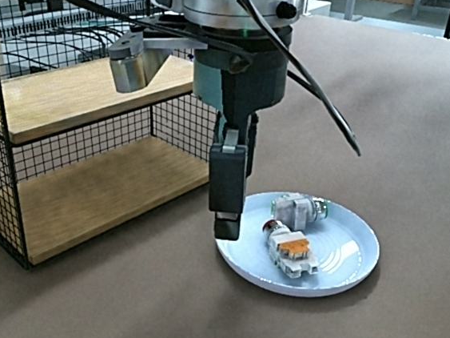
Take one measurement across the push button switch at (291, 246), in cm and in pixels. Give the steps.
Physical size ~ 4.5 cm
Edges: (270, 258), (306, 239)
Size in pixels = sqrt((306 - 270)**2 + (258 - 239)**2) = 41 px
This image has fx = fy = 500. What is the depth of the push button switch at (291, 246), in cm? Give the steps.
Depth = focal length * physical size / size in pixels = 500 * 4.5 / 41 = 54.9 cm
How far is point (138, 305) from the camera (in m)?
0.500
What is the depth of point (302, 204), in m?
0.590
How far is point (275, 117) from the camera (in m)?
0.931
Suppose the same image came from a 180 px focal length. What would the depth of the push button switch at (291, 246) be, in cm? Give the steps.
Depth = focal length * physical size / size in pixels = 180 * 4.5 / 41 = 19.8 cm
